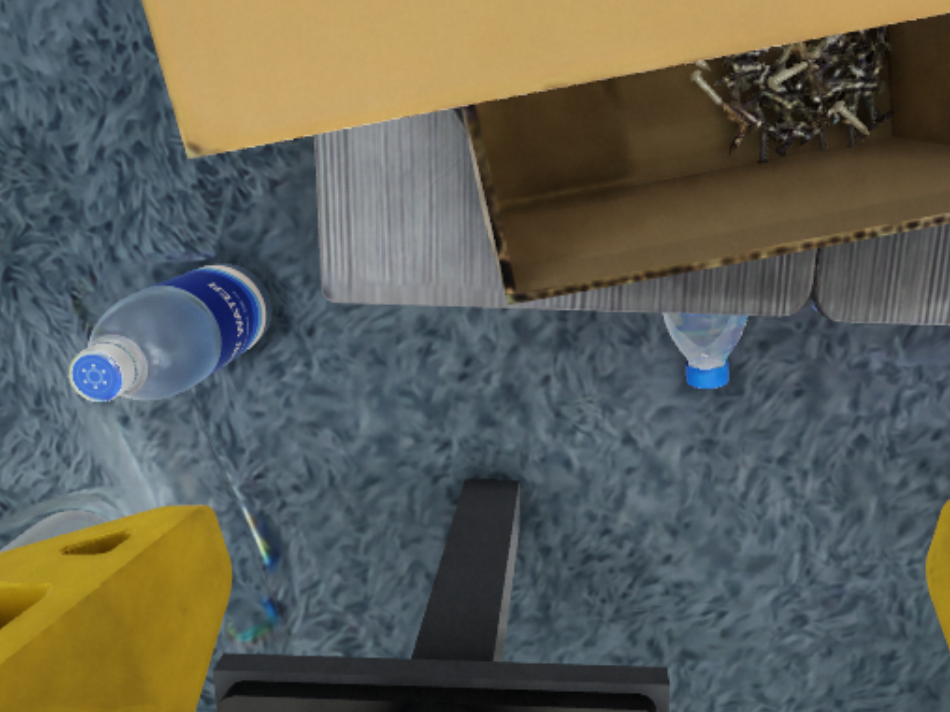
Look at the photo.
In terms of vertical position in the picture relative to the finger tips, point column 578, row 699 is further down.
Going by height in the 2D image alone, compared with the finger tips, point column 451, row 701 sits lower.
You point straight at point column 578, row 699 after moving 1 cm right and 25 cm down.
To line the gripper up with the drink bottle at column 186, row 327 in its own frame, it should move 22 cm left and 16 cm down.
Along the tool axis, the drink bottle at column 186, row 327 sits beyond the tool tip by 32 cm.
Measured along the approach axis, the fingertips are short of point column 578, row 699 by 14 cm.
